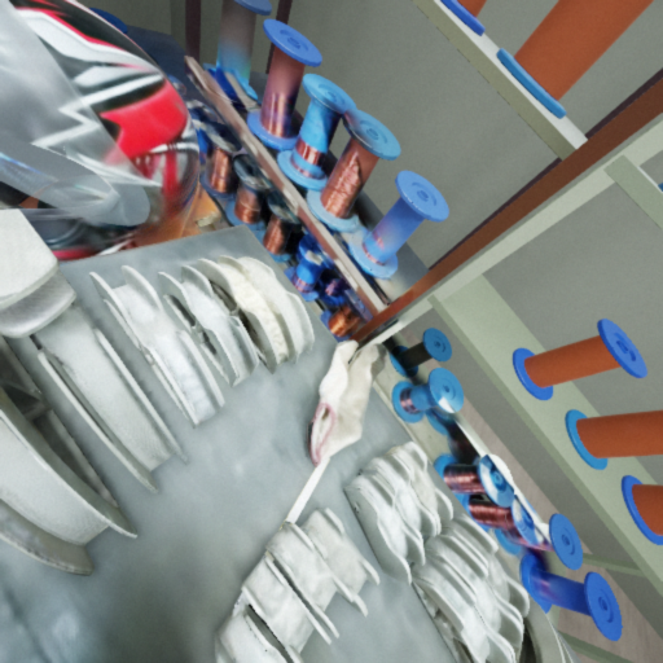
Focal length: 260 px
Prompt: What is the depth value of the solid former @ (395, 473), in centimeters? Roughly is fine. Spell it out.
Response: Thirty-three centimetres

Prompt: Give me the depth of pixel (466, 543). Answer in centimeters. Roughly is fine. Spell it out.
Response: Thirty-one centimetres

Prompt: Please estimate how far pixel (127, 70) lies from the solid former @ (395, 473). Answer in centimeters. Roughly is fine. Spell it out.
Response: Fifty-seven centimetres

Prompt: From this vantage point, how far off is pixel (127, 70), in centimeters? Roughly is fine. Spell it out.
Response: Thirty centimetres

Prompt: How far does the camera sit from pixel (509, 263), in centimeters? Roughly is fine. Spell it out.
Response: One hundred thirty-four centimetres

Prompt: How far is pixel (228, 284) from where the picture was taken, in centimeters? Roughly is fine. Spell it out.
Response: Thirty-one centimetres

